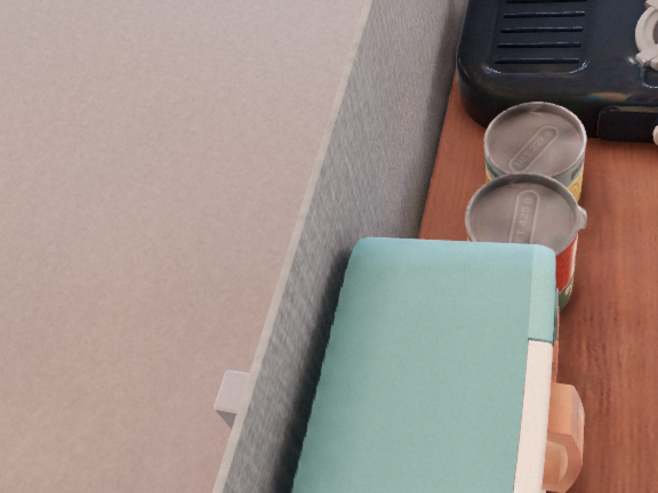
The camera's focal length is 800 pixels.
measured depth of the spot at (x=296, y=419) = 0.38 m
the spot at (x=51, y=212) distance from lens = 1.65 m
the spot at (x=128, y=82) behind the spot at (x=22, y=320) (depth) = 0.30 m
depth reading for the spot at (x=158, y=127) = 1.72 m
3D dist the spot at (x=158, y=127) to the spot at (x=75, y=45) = 0.40 m
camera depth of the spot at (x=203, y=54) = 1.81 m
